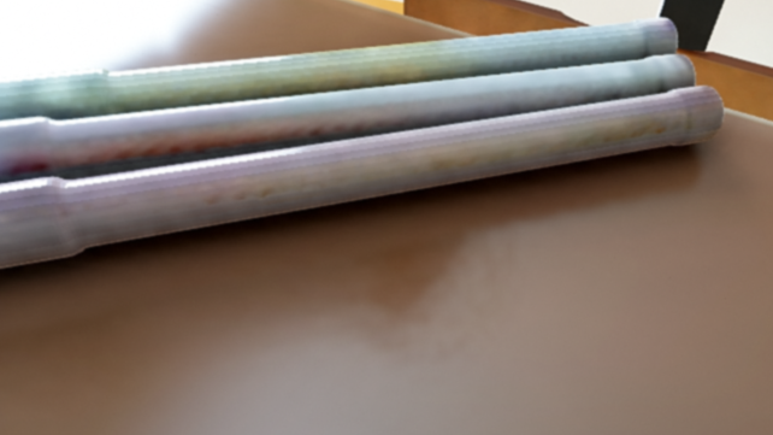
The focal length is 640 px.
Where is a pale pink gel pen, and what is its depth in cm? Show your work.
Location: (332, 181)
Edges: (59, 216), (723, 120)
Size in pixels = √((723 - 59)² + (216 - 120)²) = 671 px
Real size ≈ 9.9 cm
Distance = focal length · real size / size in pixels = 640 · 9.9 / 671 = 9.4 cm
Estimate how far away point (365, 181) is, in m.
0.09
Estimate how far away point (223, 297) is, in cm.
8.4
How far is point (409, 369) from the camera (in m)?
0.08
